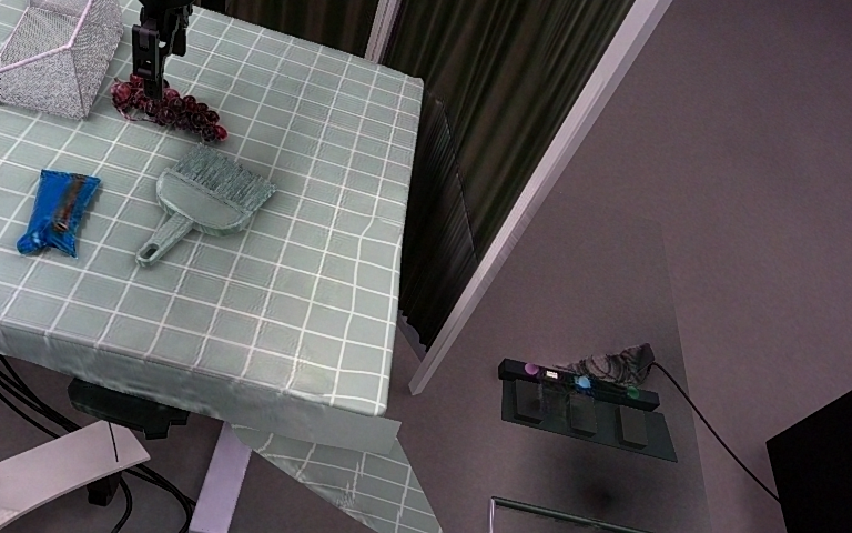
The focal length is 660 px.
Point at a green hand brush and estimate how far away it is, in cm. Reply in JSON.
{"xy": [212, 212], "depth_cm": 78.9}
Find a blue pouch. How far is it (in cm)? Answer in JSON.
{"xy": [62, 214], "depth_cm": 71.7}
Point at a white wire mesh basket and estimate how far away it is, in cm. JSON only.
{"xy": [23, 62], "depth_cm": 77.2}
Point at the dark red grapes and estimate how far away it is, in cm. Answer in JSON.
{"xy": [199, 120], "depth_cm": 85.3}
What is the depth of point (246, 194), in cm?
82.3
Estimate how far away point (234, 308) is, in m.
0.735
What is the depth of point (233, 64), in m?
0.982
